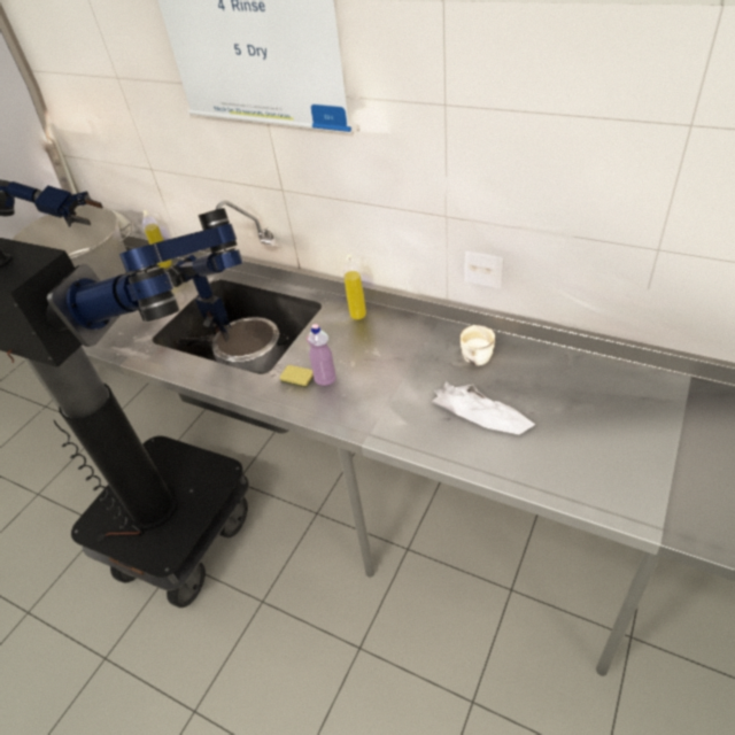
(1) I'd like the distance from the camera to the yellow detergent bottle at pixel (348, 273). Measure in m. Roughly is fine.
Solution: Around 2.0 m.
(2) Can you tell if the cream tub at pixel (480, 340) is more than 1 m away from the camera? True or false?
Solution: True.
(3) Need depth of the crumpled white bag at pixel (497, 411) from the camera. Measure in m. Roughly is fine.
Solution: Around 1.7 m.
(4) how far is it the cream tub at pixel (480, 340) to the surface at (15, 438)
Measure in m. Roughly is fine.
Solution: Around 2.5 m.
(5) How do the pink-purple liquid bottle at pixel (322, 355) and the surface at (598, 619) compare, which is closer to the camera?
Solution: The pink-purple liquid bottle at pixel (322, 355).
